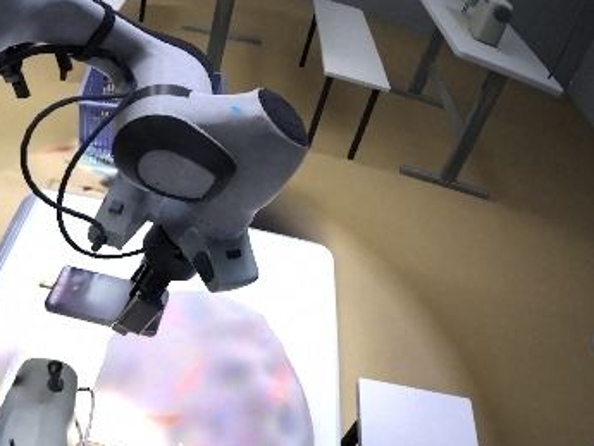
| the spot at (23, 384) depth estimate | 0.5 m. |
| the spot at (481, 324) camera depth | 2.3 m. |
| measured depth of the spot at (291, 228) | 2.4 m. |
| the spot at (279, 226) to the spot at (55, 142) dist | 1.0 m. |
